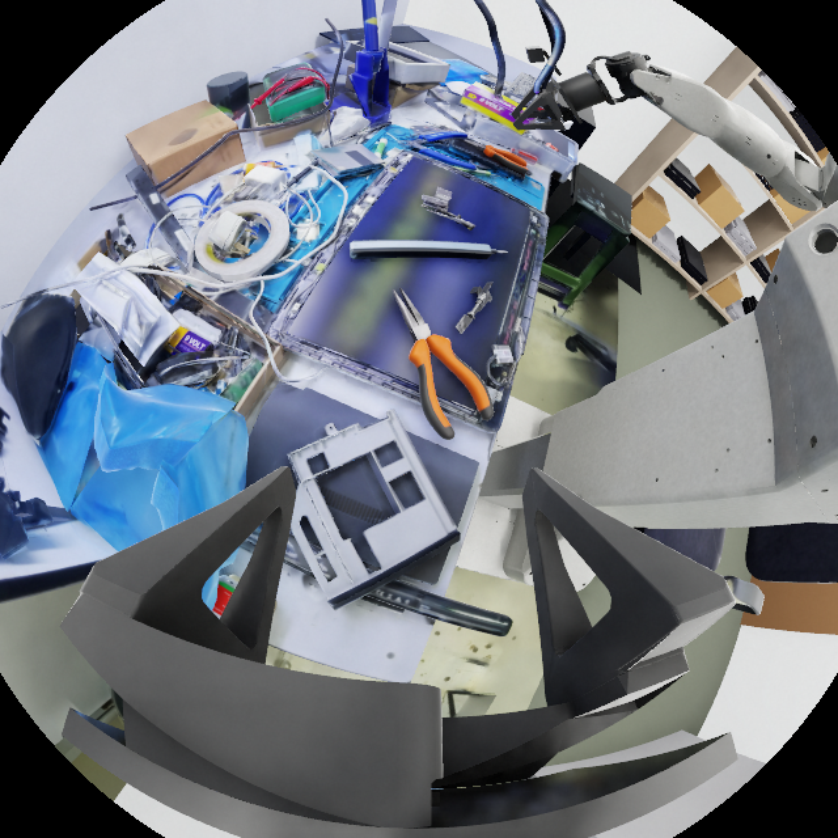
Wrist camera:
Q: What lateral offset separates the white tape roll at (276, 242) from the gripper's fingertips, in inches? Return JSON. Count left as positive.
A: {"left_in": 6.3}
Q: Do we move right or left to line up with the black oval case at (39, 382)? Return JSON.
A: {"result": "left"}
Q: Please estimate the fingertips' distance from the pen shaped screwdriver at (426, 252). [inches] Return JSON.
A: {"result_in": 12.8}
